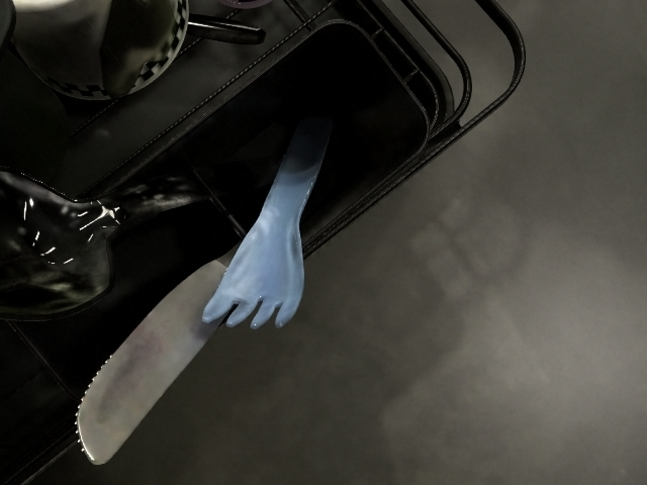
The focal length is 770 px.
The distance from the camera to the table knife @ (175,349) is 8.4 inches.
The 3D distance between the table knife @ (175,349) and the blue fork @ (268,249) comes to 2.2 inches.
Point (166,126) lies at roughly 15.7 inches from the camera.
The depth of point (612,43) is 16.7 inches.
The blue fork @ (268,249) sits 10.2 inches from the camera.
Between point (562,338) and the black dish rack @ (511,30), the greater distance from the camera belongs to point (562,338).
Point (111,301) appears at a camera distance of 13.9 inches.
